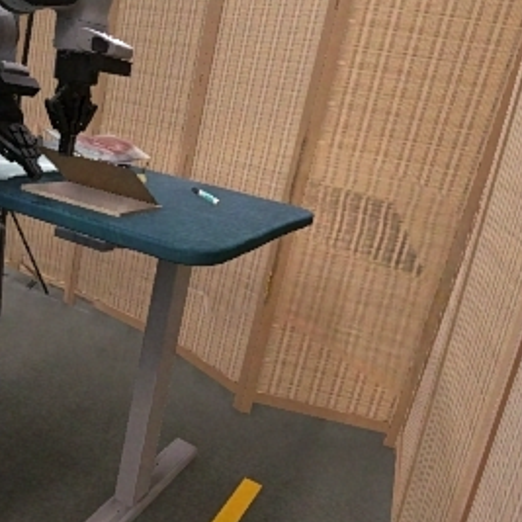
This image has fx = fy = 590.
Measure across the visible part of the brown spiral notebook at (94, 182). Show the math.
Real span ~ 9.0 cm
Opposite edges: (87, 209), (101, 160)
Apparent span = sqrt((101 - 87)**2 + (209 - 160)**2) = 51 px
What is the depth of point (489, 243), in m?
1.124
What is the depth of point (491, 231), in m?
1.133
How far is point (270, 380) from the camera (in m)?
1.920
